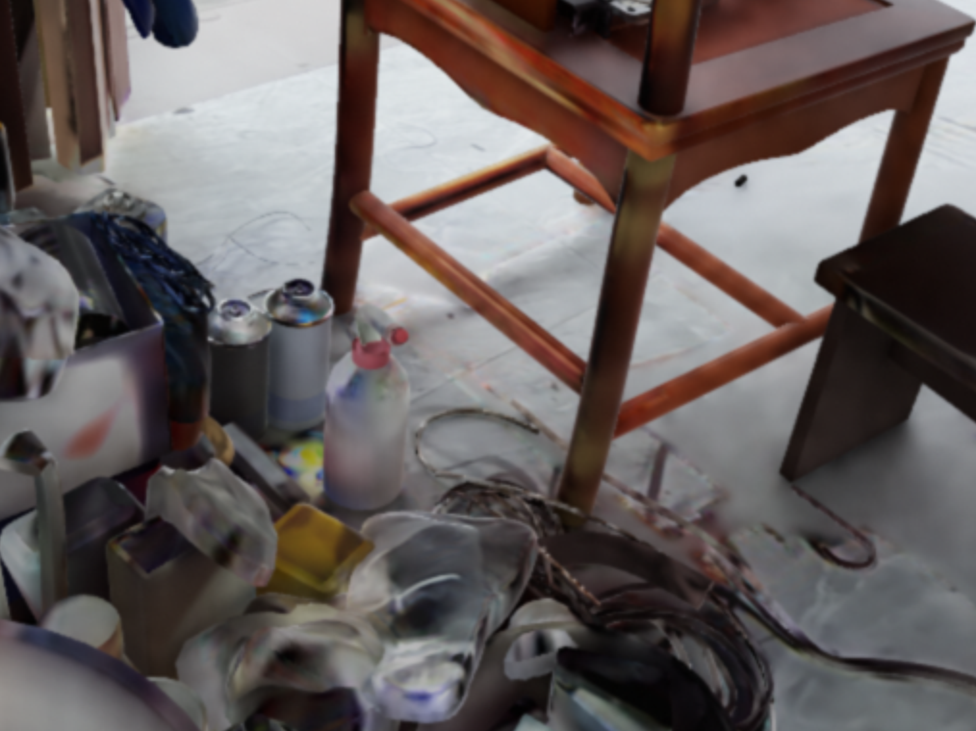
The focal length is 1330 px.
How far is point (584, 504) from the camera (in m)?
1.21
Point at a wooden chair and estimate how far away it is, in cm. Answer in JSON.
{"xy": [767, 79], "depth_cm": 104.7}
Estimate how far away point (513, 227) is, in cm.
159.2
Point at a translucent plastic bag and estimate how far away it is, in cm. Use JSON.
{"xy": [409, 601], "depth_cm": 93.5}
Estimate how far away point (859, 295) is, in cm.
114.7
